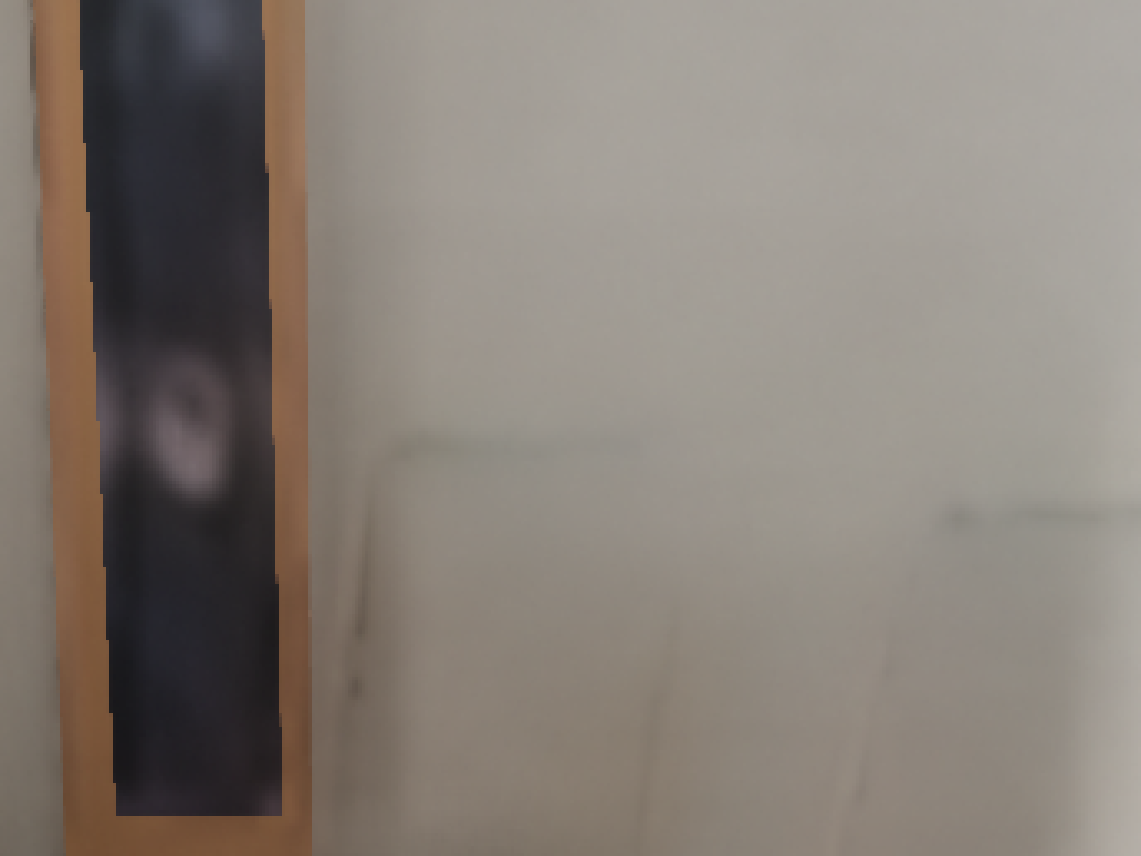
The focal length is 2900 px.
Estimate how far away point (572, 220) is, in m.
0.172
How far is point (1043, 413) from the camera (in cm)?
17.6
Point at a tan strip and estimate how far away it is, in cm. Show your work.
Location: (144, 293)
Edges: (50, 470), (307, 467)
Apparent size = sqrt((307 - 50)^2 + (470 - 467)^2) = 257 px
True size: about 1.6 cm
Depth = focal length * true size / apparent size = 2900 * 1.6 / 257 = 18.1 cm
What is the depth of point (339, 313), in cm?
17.4
